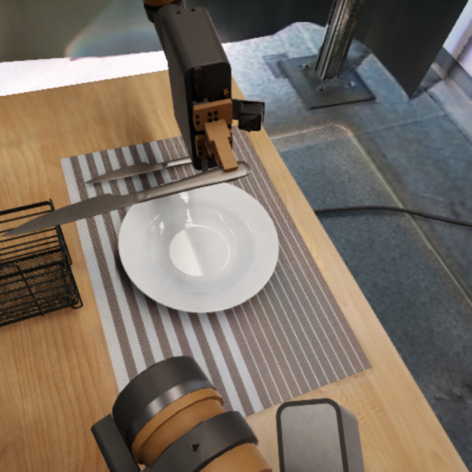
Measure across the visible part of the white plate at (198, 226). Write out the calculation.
True span ≈ 20.6 cm
Opposite edges: (125, 270), (276, 232)
Span in pixels = √((276 - 125)² + (270 - 232)²) = 156 px
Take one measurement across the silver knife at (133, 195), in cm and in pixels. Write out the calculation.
True span ≈ 21.3 cm
Opposite edges: (18, 225), (249, 166)
Span in pixels = √((249 - 18)² + (225 - 166)²) = 238 px
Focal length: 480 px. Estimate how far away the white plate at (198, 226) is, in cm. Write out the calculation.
Depth = focal length · true span / span in pixels = 480 · 20.6 / 156 = 63.4 cm
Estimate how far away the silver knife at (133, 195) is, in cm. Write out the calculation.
Depth = focal length · true span / span in pixels = 480 · 21.3 / 238 = 43.0 cm
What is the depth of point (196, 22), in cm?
46.1
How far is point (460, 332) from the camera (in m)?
1.346
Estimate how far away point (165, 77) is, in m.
0.861
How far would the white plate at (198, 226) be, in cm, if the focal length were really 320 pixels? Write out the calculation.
Depth = focal length · true span / span in pixels = 320 · 20.6 / 156 = 42.3 cm
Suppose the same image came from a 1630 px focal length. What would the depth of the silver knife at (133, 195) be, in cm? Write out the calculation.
Depth = focal length · true span / span in pixels = 1630 · 21.3 / 238 = 145.9 cm
